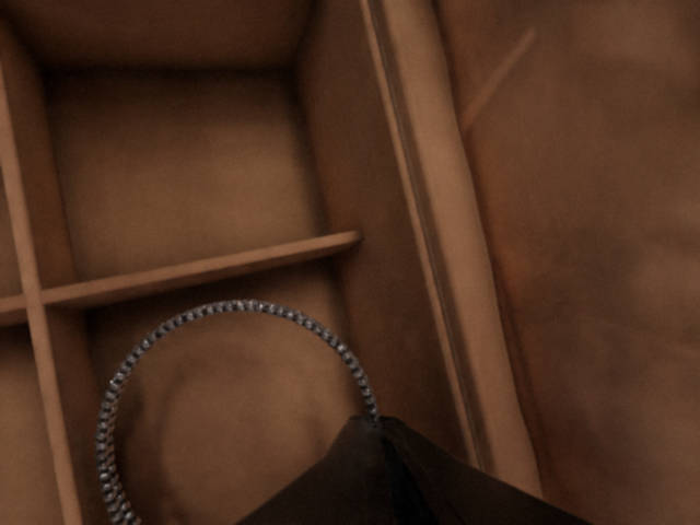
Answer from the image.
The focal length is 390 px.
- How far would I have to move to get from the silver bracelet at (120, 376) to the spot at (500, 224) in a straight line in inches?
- Around 3.8 in.
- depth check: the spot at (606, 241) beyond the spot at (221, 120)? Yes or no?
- no
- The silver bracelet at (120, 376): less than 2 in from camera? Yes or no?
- no
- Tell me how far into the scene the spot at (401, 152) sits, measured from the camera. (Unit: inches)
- It's roughly 3.5 in from the lens.
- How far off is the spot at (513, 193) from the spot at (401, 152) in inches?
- I'd say 1.1 in.
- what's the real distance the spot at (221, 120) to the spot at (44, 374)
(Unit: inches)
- It's about 3.6 in.
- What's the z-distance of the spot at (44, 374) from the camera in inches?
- The spot at (44, 374) sits about 3.3 in away.
